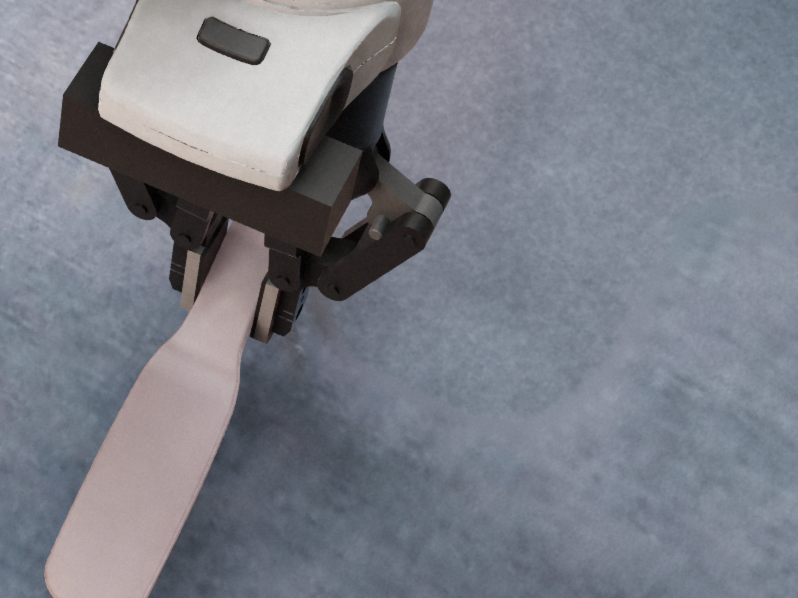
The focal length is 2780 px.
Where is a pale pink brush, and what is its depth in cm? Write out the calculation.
Position in the image: (166, 482)
Opposite edges: (122, 406), (217, 452)
Size in pixels = √((217 - 122)² + (452 - 406)²) = 106 px
Real size ≈ 3.8 cm
Depth = focal length × real size / size in pixels = 2780 × 3.8 / 106 = 99.7 cm
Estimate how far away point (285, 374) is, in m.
1.067
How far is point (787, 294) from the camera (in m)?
1.079
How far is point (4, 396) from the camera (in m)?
1.065
